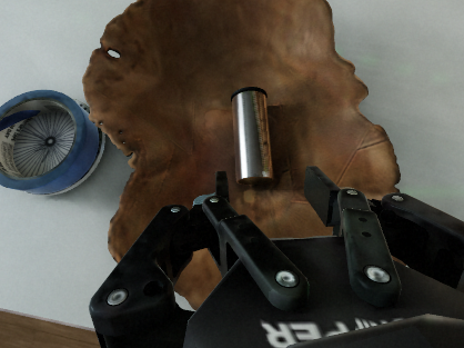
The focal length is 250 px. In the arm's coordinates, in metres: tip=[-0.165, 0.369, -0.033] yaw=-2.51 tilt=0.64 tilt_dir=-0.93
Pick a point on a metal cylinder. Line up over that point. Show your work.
Metal cylinder: at (256, 170)
Going straight down, the gripper lands at: (255, 193)
Gap right in the image ≈ -0.001 m
Gap up in the image ≈ 0.014 m
Image right, in the arm's axes = (cos(yaw), sin(yaw)) = (cos(-2.51), sin(-2.51)) = (-0.807, -0.590)
Image up, in the arm's axes = (-sin(yaw), cos(yaw)) = (0.590, -0.807)
Move = gap right · image right + gap up · image up = -0.001 · (-0.807, -0.590) + 0.014 · (0.590, -0.807) = (0.009, -0.011) m
Target = tip + move = (-0.165, 0.369) + (0.009, -0.011) = (-0.156, 0.358) m
Distance to move = √(0.009² + (-0.011)²) = 0.014 m
Lined up before moving (within 0.02 m)? 0.014 < 0.02, so yes
